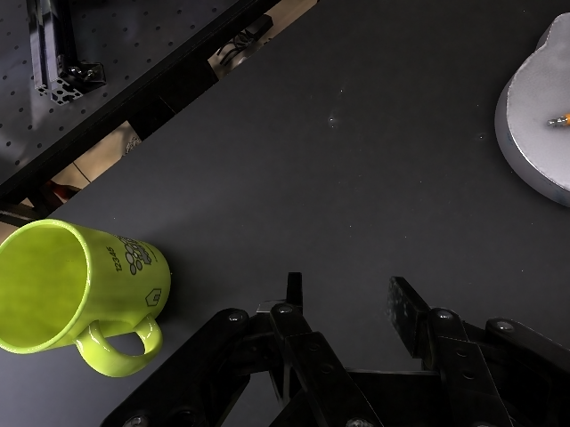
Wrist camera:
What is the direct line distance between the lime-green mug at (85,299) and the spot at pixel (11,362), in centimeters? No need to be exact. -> about 20 centimeters
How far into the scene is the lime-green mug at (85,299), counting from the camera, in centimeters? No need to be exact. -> about 19 centimeters
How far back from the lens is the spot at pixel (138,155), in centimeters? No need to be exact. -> about 33 centimeters
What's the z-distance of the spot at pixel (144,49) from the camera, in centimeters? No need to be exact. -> about 34 centimeters
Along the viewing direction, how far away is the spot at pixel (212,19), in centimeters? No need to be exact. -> about 33 centimeters
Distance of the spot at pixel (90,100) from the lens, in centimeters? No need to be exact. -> about 34 centimeters
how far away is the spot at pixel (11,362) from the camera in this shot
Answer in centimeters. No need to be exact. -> about 30 centimeters
